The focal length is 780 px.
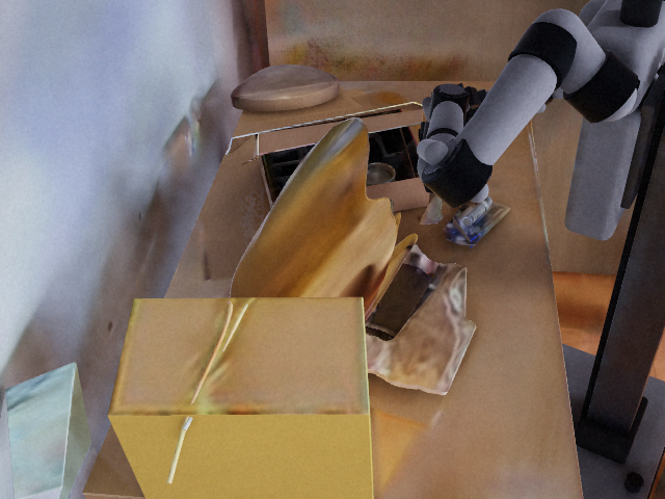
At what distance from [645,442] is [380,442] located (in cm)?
90.8

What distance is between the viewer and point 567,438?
129.2 centimetres

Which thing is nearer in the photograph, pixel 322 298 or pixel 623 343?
pixel 322 298

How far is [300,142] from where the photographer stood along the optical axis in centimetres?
155.6

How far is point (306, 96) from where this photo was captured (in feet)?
6.738

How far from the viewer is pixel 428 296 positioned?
1529 mm

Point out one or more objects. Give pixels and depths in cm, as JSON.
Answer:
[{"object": "crumpled plastic sleeve", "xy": [428, 358], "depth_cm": 138.9}, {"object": "small plastic packet", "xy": [467, 228], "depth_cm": 164.2}]

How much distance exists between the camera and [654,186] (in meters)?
1.367

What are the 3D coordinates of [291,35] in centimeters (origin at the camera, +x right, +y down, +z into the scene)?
(-12.2, -63.7, 231.9)

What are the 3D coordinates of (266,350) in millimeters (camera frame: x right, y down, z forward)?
(-99, 152, 1169)

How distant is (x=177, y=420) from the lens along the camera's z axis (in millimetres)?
1101

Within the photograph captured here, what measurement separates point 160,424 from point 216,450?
3.79 inches

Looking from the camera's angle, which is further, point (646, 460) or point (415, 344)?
point (646, 460)

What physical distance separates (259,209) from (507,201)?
0.562 m

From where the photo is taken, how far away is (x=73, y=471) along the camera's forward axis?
4.160ft

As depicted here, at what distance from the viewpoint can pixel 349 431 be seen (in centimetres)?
110.2

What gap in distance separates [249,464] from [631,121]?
823mm

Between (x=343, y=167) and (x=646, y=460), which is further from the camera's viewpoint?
(x=646, y=460)
